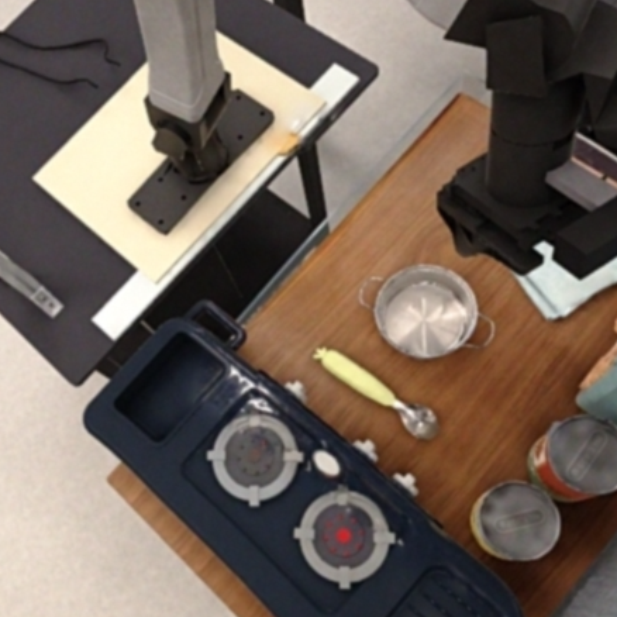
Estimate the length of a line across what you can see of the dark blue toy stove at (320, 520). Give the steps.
Physical size: about 16.2 cm
Opposite edges: (250, 591), (376, 466)
Size in the image = sqrt((376 - 250)^2 + (591 - 466)^2) = 177 px
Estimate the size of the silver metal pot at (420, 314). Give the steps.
Physical size: about 9.9 cm
Opposite edges: (377, 323), (475, 300)
Size in the image = sqrt((475 - 377)^2 + (323 - 300)^2) = 101 px
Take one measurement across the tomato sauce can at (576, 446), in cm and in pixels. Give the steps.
Physical size: about 6.6 cm
Opposite edges: (569, 418), (590, 497)
Size in the image = sqrt((590 - 569)^2 + (497 - 418)^2) = 82 px
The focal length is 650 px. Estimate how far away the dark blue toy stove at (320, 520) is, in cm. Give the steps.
Depth = focal length * physical size / size in the image = 650 * 16.2 / 177 = 59.5 cm
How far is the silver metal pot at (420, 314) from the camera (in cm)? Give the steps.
Depth = focal length * physical size / size in the image = 650 * 9.9 / 101 = 63.7 cm
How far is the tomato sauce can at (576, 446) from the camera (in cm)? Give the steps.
Depth = focal length * physical size / size in the image = 650 * 6.6 / 82 = 52.3 cm
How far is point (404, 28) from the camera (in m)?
1.604
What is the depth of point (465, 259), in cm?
69.2
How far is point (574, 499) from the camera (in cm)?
57.6
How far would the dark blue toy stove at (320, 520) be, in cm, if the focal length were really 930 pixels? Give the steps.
Depth = focal length * physical size / size in the image = 930 * 16.2 / 177 = 85.1 cm
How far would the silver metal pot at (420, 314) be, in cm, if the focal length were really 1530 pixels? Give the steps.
Depth = focal length * physical size / size in the image = 1530 * 9.9 / 101 = 150.0 cm
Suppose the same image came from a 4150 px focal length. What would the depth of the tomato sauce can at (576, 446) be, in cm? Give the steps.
Depth = focal length * physical size / size in the image = 4150 * 6.6 / 82 = 334.0 cm
